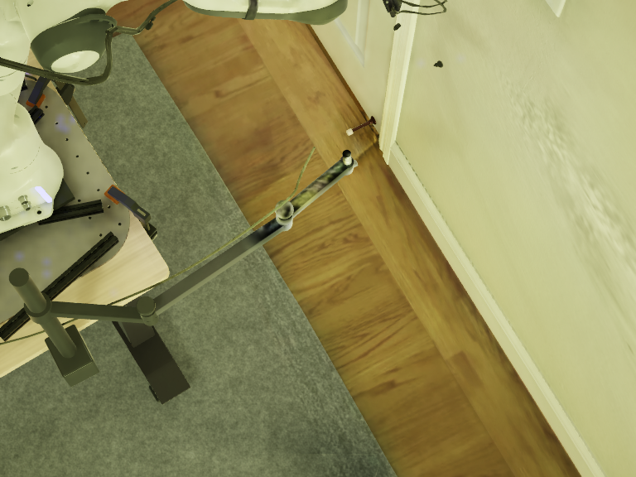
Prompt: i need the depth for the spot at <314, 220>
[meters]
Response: 3.17 metres

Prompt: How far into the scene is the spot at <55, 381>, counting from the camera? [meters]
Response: 3.02 metres

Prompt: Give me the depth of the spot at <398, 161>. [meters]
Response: 3.12 metres

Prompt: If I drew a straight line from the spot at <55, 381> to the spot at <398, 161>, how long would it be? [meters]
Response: 0.99 metres

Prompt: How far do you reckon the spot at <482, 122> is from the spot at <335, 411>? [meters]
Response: 0.88 metres

